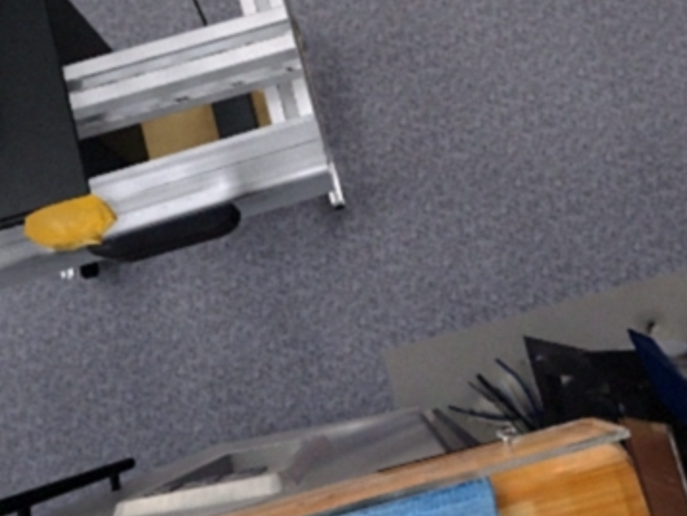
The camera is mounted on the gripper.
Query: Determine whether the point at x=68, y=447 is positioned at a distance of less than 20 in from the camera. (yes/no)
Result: no
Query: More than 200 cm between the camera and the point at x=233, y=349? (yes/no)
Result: no
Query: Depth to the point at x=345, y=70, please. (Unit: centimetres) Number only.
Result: 89.7
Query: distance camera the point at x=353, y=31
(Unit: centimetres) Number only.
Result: 91.3
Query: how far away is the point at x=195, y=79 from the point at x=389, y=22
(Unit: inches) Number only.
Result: 30.9
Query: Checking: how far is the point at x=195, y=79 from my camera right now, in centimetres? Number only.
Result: 21.6
